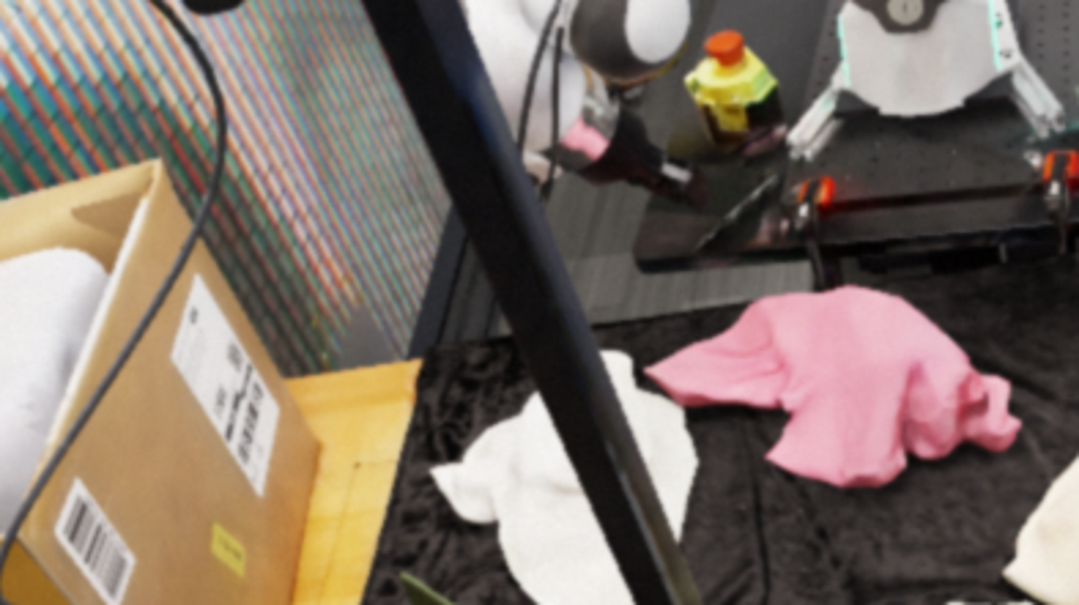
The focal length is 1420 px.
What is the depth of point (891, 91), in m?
1.361
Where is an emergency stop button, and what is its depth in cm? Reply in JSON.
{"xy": [759, 121], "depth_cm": 143.7}
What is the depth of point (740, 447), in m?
1.141
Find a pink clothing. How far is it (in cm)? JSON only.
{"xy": [850, 392], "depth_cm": 109.5}
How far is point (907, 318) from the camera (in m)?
1.117
